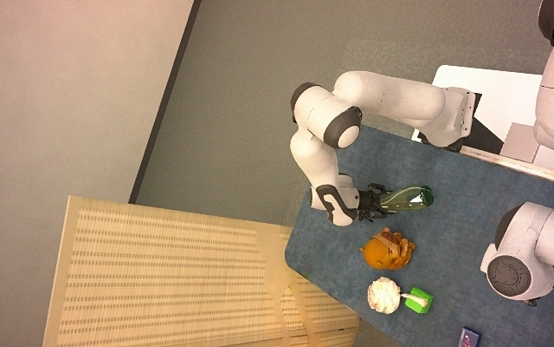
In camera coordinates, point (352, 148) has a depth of 1.73 meters.
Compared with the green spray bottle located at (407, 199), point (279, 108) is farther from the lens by 1.78 meters.
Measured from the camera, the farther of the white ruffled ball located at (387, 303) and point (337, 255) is point (337, 255).
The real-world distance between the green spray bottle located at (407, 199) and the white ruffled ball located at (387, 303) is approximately 0.37 meters.
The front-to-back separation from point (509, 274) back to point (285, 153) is 2.35 meters.
